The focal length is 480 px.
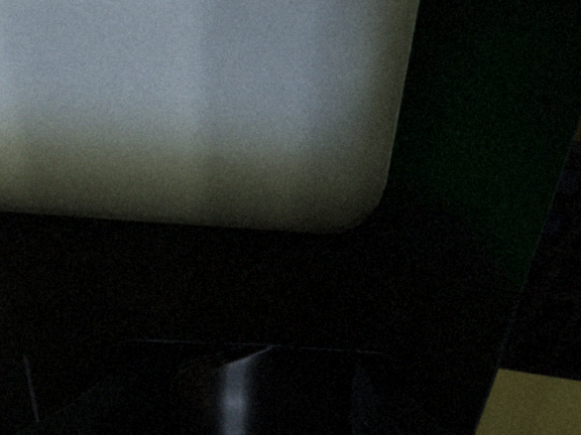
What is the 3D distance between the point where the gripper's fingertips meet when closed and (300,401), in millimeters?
13

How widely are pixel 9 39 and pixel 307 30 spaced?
50 millimetres

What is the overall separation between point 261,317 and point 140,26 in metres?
0.056

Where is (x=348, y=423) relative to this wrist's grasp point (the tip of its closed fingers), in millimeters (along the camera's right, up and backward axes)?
(22, -16, -8)

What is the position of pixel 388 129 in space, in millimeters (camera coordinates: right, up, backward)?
(18, 16, -88)

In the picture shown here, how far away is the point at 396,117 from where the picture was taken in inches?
3.44

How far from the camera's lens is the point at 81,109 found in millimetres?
85

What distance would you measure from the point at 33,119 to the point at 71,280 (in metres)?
0.030

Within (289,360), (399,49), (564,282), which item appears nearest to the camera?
(399,49)

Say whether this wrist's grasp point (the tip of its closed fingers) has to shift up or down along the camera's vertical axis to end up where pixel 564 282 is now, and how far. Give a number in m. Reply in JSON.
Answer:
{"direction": "down", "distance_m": 0.077}

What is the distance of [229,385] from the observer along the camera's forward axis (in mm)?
113

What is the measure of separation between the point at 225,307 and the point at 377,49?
0.175 ft

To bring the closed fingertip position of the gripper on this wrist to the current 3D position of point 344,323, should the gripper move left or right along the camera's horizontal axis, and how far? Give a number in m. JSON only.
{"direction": "right", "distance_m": 0.017}

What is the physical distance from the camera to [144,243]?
87mm

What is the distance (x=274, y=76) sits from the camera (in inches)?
3.28

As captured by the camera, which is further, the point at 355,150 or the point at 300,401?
the point at 300,401

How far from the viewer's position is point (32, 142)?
0.088m

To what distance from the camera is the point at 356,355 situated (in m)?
0.126

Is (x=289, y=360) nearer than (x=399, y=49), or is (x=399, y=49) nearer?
(x=399, y=49)

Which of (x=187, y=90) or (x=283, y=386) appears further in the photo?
(x=283, y=386)

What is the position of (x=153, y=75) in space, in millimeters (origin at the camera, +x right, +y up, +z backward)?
(-24, 25, -83)

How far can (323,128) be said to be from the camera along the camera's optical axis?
0.087 meters

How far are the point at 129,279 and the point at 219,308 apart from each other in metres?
0.017

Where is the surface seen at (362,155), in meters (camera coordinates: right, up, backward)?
(0.014, 0.012, -0.090)

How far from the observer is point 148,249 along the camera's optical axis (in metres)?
0.085

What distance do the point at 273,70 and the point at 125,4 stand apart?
2.7cm

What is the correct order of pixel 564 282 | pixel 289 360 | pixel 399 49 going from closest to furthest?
1. pixel 399 49
2. pixel 289 360
3. pixel 564 282
